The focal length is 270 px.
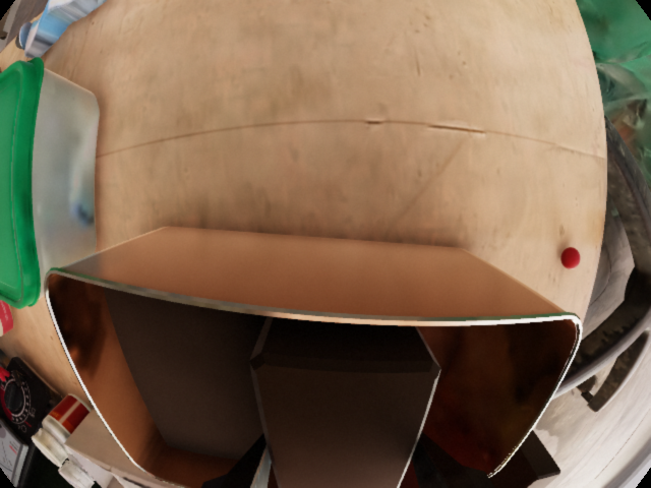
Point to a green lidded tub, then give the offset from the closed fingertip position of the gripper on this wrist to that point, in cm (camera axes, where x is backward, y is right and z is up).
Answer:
[57, 235], offset (-1.7, -15.0, 7.1)

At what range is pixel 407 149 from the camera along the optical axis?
129mm

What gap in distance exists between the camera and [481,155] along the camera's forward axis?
0.422 ft

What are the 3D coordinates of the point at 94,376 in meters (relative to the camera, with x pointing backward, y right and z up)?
(-0.080, -0.103, -0.059)

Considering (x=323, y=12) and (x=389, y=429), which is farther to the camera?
(x=323, y=12)

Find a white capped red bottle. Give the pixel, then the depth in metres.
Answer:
(71, 416), 0.153 metres

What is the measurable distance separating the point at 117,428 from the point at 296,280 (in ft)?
0.410

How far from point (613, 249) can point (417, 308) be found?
479 millimetres

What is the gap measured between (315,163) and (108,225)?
139mm

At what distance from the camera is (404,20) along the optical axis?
11.1cm

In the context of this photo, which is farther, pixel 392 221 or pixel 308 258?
pixel 392 221

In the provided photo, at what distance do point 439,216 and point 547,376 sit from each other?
0.096m

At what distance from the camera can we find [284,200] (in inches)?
5.32

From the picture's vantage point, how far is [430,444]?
0.062 meters

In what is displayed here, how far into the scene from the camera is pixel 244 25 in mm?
112

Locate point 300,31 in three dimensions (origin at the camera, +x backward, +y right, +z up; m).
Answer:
(-0.114, -0.013, 0.114)

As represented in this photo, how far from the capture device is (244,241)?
0.119 metres

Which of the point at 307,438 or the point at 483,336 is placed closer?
the point at 307,438

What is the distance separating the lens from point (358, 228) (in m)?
0.138
